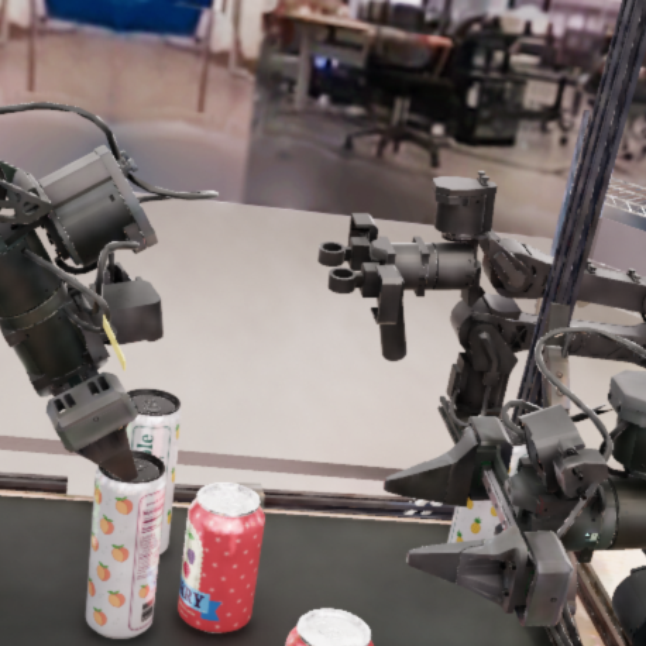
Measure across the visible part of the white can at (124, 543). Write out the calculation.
True size: about 5.7 cm
Edges: (90, 541), (159, 546)
Size in the image = sqrt((159 - 90)^2 + (546 - 541)^2) = 69 px
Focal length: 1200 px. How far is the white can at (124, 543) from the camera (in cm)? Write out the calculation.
Distance = focal length * true size / size in the image = 1200 * 5.7 / 69 = 99.1 cm
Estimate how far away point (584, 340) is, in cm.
148.3
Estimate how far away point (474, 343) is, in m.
1.448
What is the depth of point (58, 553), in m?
1.130
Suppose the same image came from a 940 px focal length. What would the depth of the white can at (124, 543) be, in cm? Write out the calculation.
Distance = focal length * true size / size in the image = 940 * 5.7 / 69 = 77.7 cm
